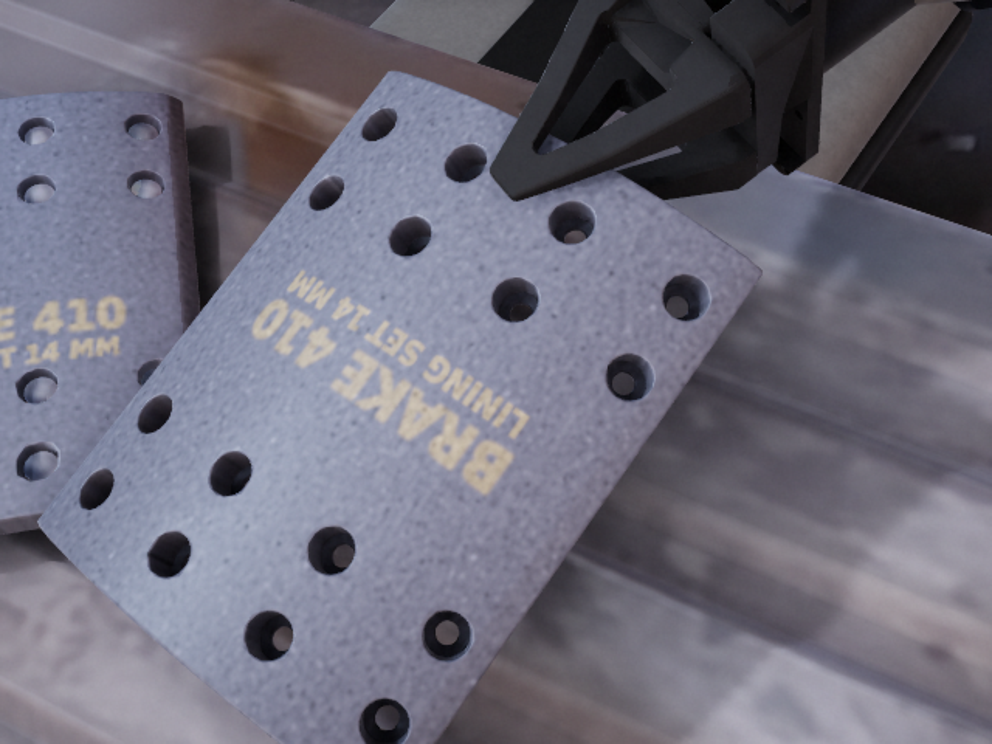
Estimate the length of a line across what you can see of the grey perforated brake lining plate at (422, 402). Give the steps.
Physical size ≈ 19.1 cm
Opposite edges: (199, 679), (590, 176)
Size in the image = sqrt((590 - 199)^2 + (679 - 176)^2) = 637 px
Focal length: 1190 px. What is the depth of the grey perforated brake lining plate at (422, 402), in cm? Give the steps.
Distance from the camera = focal length * physical size / size in the image = 1190 * 19.1 / 637 = 35.7 cm
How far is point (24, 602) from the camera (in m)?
0.430
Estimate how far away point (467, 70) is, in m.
0.541
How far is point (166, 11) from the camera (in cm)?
56.9
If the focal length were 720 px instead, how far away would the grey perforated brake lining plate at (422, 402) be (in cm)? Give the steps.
Distance from the camera = focal length * physical size / size in the image = 720 * 19.1 / 637 = 21.6 cm
